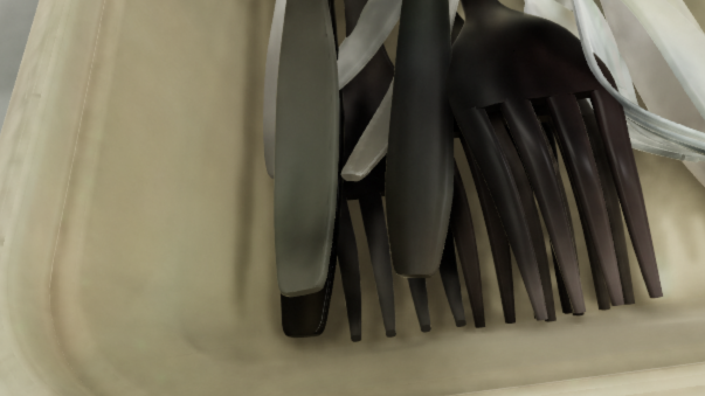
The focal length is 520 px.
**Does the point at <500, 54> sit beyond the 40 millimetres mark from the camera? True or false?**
true

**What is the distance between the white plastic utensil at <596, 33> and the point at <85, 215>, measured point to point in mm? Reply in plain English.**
96 millimetres

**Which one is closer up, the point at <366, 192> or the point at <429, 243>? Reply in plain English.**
Should be the point at <429, 243>.

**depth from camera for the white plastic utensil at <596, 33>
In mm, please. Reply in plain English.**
Roughly 101 millimetres.

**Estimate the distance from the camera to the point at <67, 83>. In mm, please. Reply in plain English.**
Looks like 73 millimetres.

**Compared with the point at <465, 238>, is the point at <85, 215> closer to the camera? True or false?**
true

